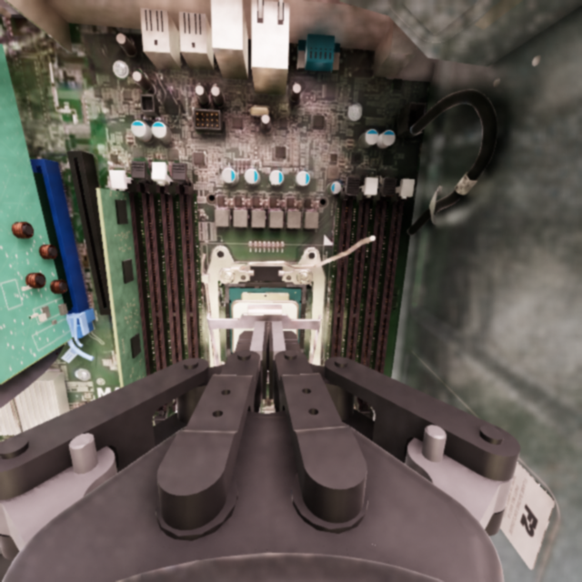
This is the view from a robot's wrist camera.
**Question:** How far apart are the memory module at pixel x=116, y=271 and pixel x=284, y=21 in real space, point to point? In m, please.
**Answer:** The actual distance between the memory module at pixel x=116, y=271 and pixel x=284, y=21 is close to 0.141 meters.

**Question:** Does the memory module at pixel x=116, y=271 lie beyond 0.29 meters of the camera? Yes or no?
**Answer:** No.

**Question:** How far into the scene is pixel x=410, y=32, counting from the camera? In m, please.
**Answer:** Measured from the camera, pixel x=410, y=32 is 0.122 meters away.

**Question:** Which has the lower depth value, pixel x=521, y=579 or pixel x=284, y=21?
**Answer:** In this photo, of pixel x=521, y=579 and pixel x=284, y=21, the one closer to the camera is pixel x=521, y=579.

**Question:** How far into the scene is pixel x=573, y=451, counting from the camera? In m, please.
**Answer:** The range from the camera to pixel x=573, y=451 is 0.089 meters.

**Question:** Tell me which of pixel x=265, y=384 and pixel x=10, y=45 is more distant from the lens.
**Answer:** Between pixel x=265, y=384 and pixel x=10, y=45, the more distant from the lens is pixel x=10, y=45.

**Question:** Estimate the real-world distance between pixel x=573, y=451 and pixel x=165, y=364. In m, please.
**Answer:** Going straight from pixel x=573, y=451 to pixel x=165, y=364 covers 0.196 meters.

